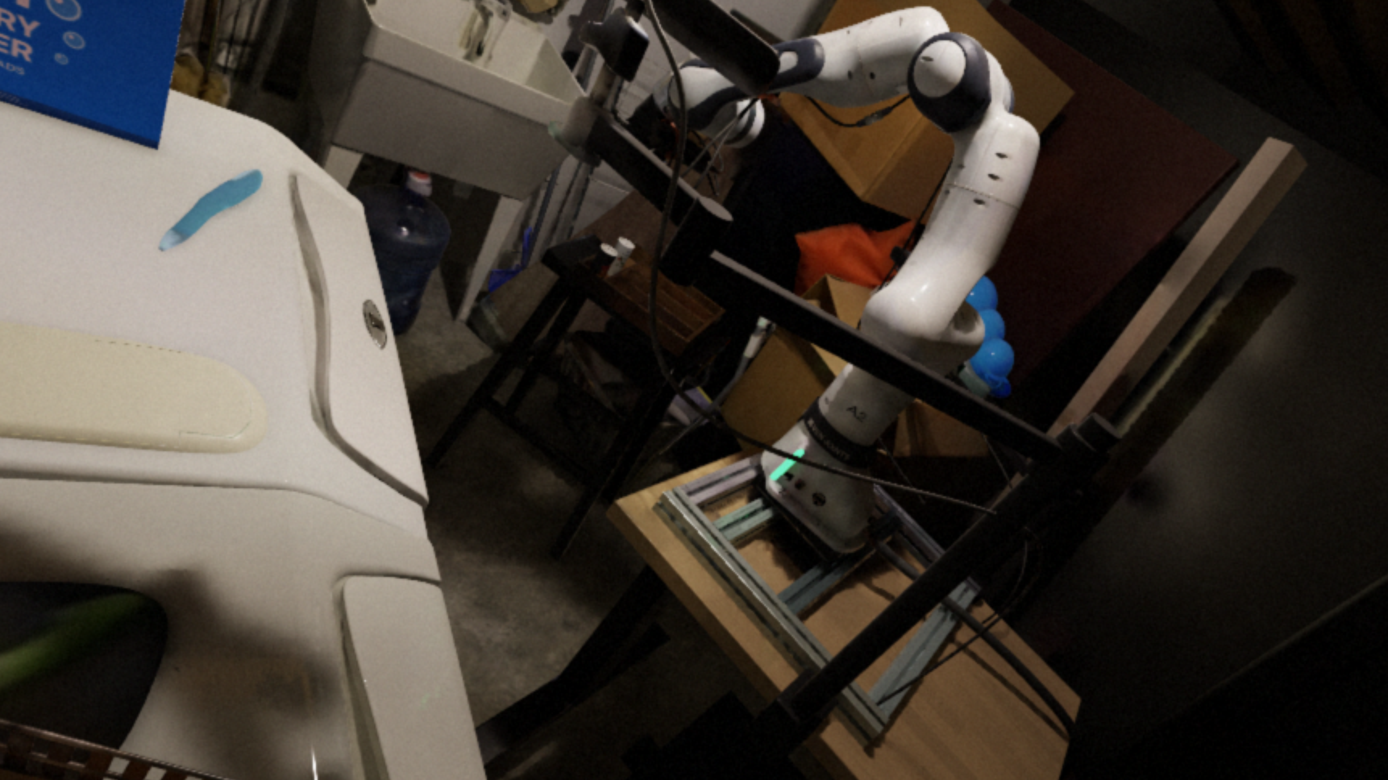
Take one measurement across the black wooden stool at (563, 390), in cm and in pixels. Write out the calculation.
Physical span ≈ 47.6 cm
Endpoints: (501, 354), (649, 440)
Span in pixels = √((649 - 501)² + (440 - 354)²) = 171 px
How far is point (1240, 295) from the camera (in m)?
2.244
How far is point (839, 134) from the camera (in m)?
2.248
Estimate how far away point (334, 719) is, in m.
0.567
